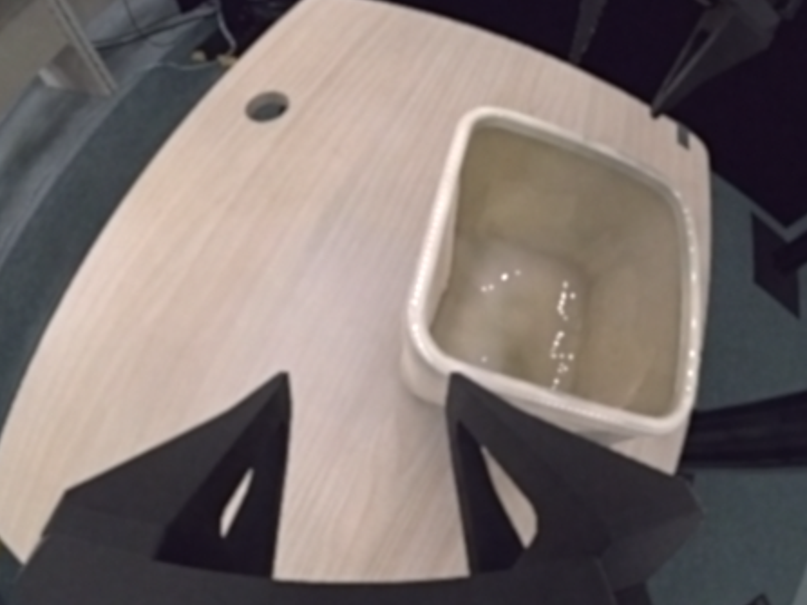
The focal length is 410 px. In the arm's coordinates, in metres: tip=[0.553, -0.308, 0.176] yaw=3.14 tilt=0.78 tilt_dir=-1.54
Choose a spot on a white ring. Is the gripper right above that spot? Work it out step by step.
White ring: at (690, 305)
Where the gripper would land: (368, 416)
Error right in the image ≈ 0.175 m
Error up in the image ≈ 0.038 m
Image right, in the arm's axes = (cos(yaw), sin(yaw)) = (cos(3.14), sin(3.14)) = (-1.000, 0.002)
Image up, in the arm's axes = (-sin(yaw), cos(yaw)) = (-0.002, -1.000)
Move = error right × image right + error up × image up = 0.175 × (-1.000, 0.002) + 0.038 × (-0.002, -1.000) = (-0.175, -0.038) m
Target = tip + move = (0.553, -0.308) + (-0.175, -0.038) = (0.378, -0.346) m
Length of the move = √((-0.175)² + (-0.038)²) = 0.179 m
Lined up (within 0.02 m)? 0.179 ≥ 0.02, so no
